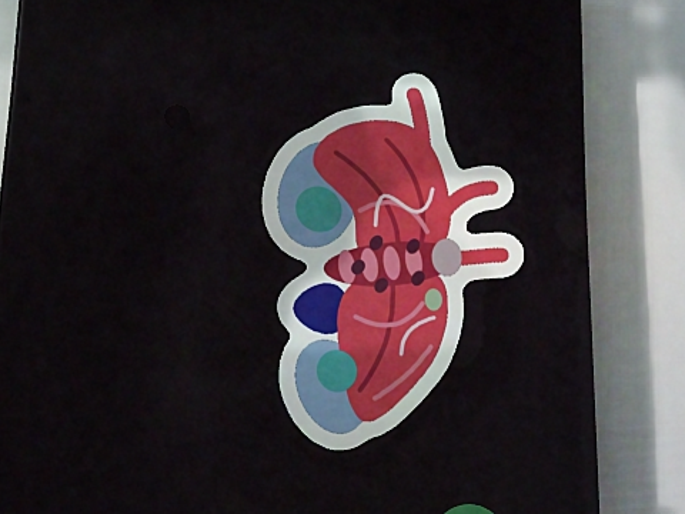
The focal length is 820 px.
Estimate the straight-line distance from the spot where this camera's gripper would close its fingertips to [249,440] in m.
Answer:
0.023

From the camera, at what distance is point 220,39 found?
116 mm

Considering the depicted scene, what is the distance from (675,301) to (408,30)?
0.065m

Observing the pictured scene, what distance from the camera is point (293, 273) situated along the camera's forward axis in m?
0.110

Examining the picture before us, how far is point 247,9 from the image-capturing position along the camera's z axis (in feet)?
0.384

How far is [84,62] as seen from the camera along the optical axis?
115 mm

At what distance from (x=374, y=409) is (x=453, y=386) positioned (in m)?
0.011

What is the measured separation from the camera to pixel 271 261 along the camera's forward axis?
110 millimetres

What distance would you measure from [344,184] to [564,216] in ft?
0.100

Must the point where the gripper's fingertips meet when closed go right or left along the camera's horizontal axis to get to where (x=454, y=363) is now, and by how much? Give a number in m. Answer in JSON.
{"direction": "right", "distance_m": 0.023}

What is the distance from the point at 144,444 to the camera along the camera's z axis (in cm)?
10.5

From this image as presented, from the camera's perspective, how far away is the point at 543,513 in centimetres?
10.4

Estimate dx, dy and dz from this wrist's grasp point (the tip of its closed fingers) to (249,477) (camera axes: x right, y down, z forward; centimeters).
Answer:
(-0.4, 0.7, 2.2)

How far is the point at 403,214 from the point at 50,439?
0.054 meters

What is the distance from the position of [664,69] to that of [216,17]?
0.080 meters

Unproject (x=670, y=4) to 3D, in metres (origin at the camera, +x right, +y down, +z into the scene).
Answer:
(0.059, -0.046, 0.147)

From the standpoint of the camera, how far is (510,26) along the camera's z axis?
117 millimetres

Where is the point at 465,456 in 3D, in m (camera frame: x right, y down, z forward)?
(0.016, 0.026, 0.106)

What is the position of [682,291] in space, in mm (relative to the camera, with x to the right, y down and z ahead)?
(58, 6, 137)

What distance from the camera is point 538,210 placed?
0.112 m
